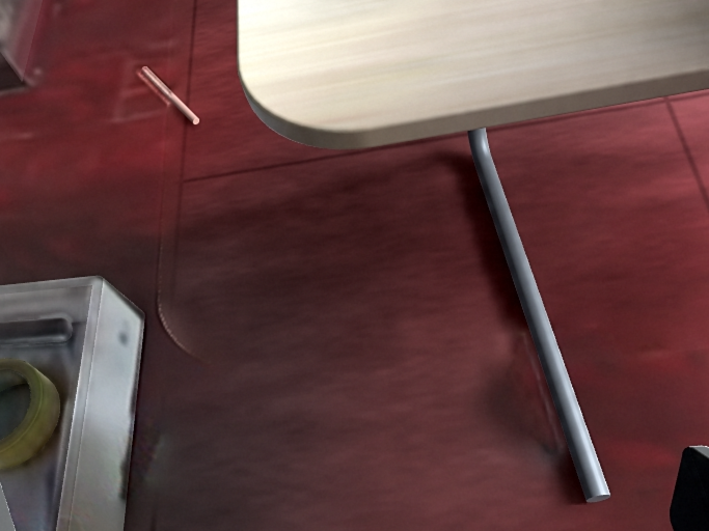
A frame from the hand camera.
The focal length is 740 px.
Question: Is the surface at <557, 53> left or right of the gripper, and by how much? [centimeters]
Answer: It's 10.0 centimeters right.

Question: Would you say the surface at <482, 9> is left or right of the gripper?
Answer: Right, I think.

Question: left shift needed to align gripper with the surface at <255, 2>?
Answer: Yes.

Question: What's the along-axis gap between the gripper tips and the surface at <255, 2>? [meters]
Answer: The surface at <255, 2>: 0.313 meters.

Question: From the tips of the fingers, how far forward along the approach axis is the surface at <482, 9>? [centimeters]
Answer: Close to 27.2 centimeters.

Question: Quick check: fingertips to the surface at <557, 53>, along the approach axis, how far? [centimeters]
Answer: Estimated 23.9 centimeters.

